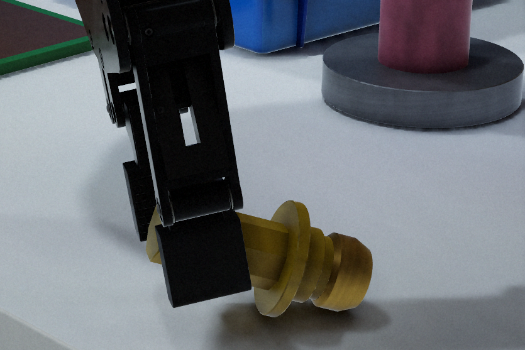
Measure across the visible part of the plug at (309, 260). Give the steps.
Physical size ≈ 2.6 cm
Edge pixels: (297, 201), (319, 307)
Apparent size = √((319 − 297)² + (307 − 201)²) = 108 px
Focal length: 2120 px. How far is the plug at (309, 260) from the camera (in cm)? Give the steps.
Depth = focal length × physical size ÷ apparent size = 2120 × 2.6 ÷ 108 = 51.0 cm
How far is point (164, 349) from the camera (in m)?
0.488
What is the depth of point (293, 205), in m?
0.500
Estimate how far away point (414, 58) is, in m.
0.643
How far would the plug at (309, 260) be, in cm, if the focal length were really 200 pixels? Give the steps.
Depth = focal length × physical size ÷ apparent size = 200 × 2.6 ÷ 108 = 4.8 cm
